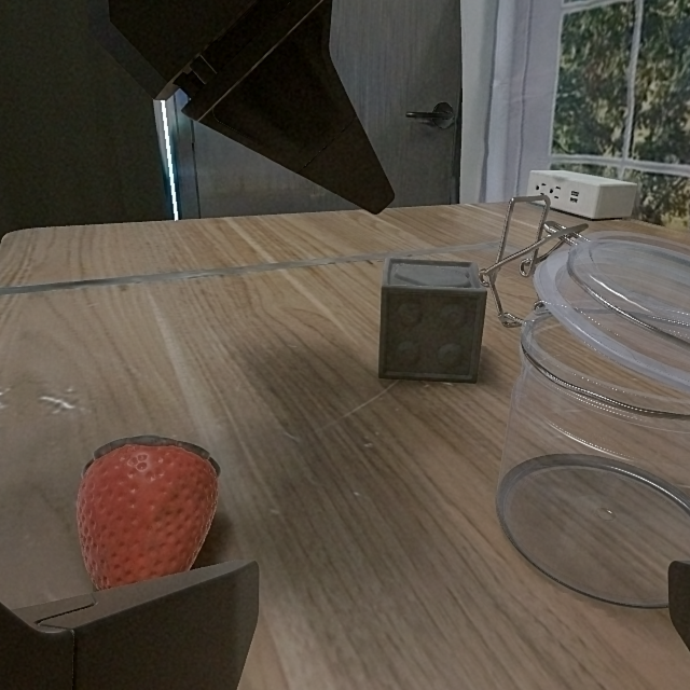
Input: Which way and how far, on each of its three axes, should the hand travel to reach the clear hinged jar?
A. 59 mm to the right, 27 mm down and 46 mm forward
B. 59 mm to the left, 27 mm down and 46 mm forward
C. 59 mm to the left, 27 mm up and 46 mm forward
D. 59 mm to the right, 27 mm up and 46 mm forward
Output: D
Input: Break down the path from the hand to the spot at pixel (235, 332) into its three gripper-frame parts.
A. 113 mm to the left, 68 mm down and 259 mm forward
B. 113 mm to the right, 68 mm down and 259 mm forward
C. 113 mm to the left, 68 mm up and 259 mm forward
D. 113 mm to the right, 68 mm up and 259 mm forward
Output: C
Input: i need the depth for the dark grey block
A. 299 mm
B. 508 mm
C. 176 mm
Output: A
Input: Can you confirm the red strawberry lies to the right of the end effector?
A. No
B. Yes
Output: A
